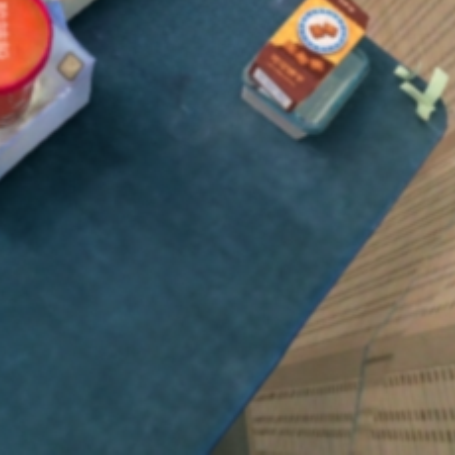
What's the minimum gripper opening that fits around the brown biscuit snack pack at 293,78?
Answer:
0.077 metres
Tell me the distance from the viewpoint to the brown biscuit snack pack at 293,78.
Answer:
0.758 metres
